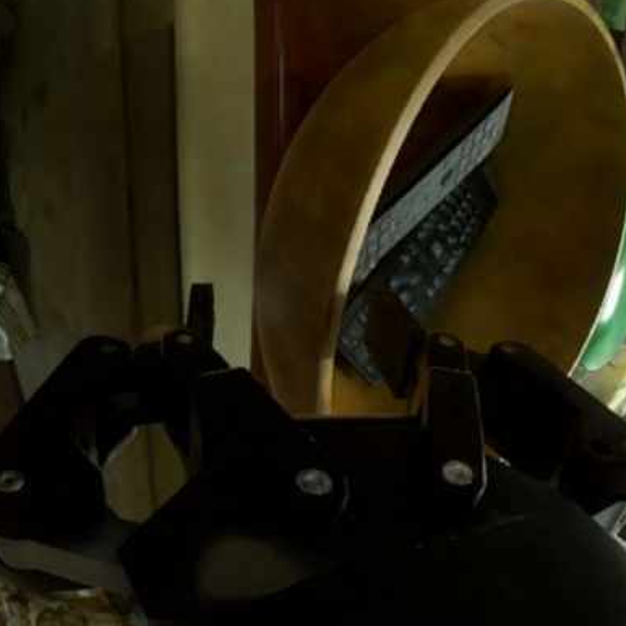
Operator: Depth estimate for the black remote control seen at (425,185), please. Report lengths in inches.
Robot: Roughly 10.3 inches from the viewpoint.
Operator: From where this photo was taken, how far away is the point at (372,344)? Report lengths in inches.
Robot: Looks like 6.7 inches.
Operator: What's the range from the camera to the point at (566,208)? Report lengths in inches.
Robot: That's 13.0 inches.
